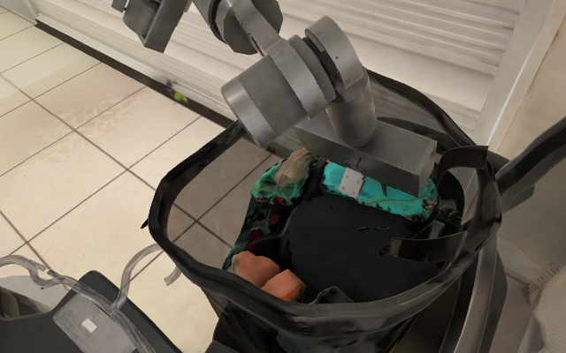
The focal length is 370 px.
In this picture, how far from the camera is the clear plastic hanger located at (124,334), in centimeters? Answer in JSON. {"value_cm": 43.4}
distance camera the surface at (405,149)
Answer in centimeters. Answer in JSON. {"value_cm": 39.8}
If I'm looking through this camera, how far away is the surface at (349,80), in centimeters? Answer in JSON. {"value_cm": 28.7}
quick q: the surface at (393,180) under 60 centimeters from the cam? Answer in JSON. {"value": true}
